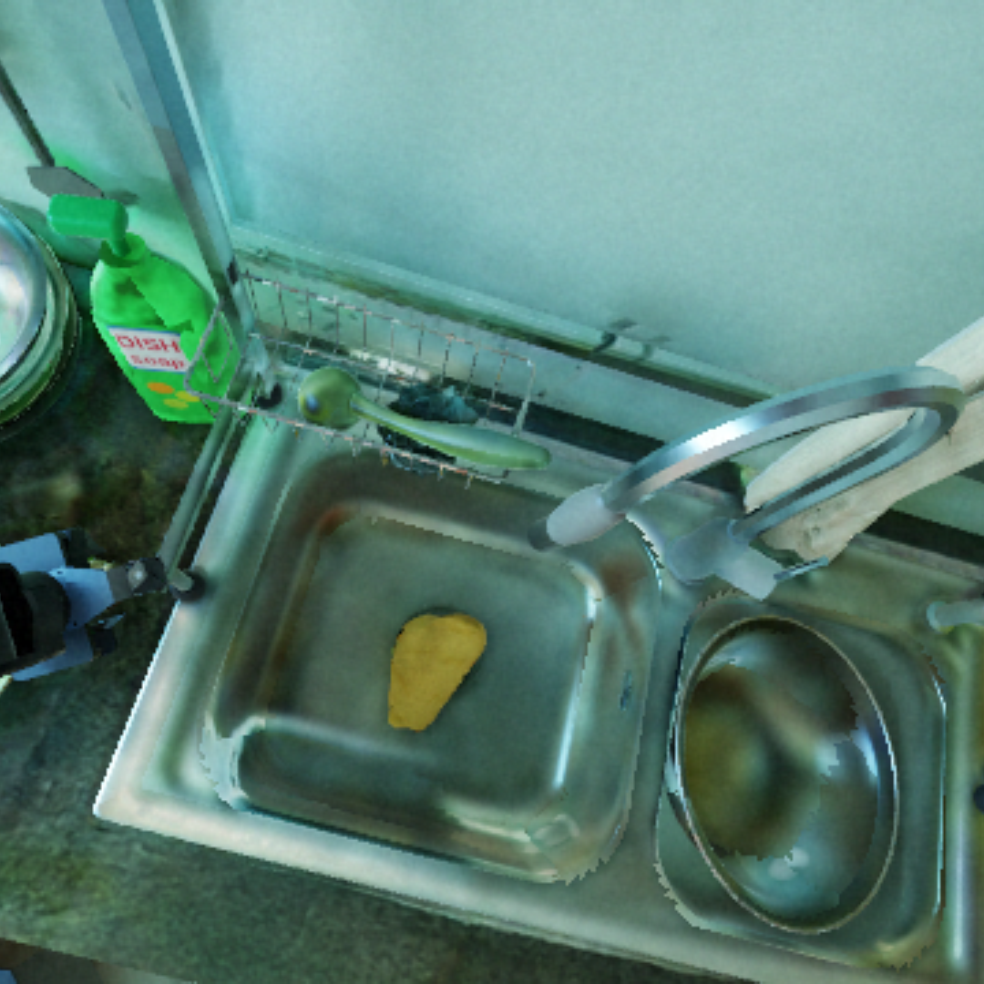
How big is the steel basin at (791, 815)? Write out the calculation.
True size ≈ 29.7 cm
Edge pixels: (713, 634), (855, 917)
Size in pixels = √((855 - 713)² + (917 - 634)²) = 317 px
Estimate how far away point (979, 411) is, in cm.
43.7
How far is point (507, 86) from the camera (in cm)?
42.8
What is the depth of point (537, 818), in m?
0.813
